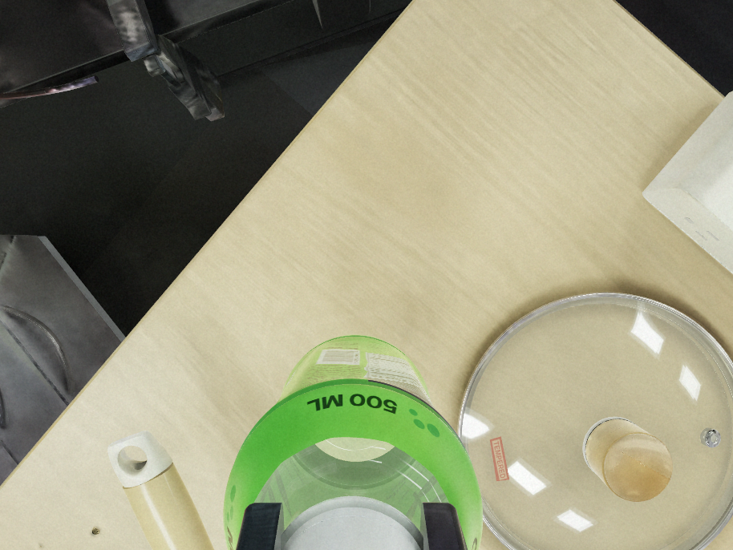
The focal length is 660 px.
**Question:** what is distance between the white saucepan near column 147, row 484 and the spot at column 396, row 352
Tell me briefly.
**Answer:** Close to 133 mm.

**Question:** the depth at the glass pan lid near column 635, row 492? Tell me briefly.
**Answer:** 335 mm from the camera.

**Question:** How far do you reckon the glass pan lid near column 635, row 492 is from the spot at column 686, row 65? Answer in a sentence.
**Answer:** The distance is about 242 mm.

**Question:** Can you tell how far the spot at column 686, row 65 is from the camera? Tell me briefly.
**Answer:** About 384 mm from the camera.

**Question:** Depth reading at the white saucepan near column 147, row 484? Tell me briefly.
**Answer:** Roughly 303 mm.

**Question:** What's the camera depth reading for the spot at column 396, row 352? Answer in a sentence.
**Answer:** The depth is 274 mm.

